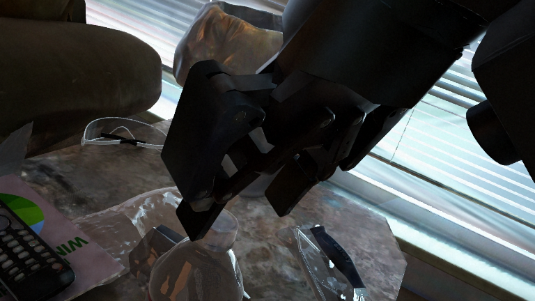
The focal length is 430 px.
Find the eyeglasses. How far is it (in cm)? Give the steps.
Position in the image: (96, 127)
Edge pixels: (85, 130), (164, 134)
Size in pixels = √((164 − 85)² + (134 − 130)²) = 79 px
Real size ≈ 12.8 cm
Depth = focal length × real size ÷ size in pixels = 430 × 12.8 ÷ 79 = 69.7 cm
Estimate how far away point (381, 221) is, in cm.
78.0
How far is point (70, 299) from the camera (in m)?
0.39
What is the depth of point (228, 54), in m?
0.58
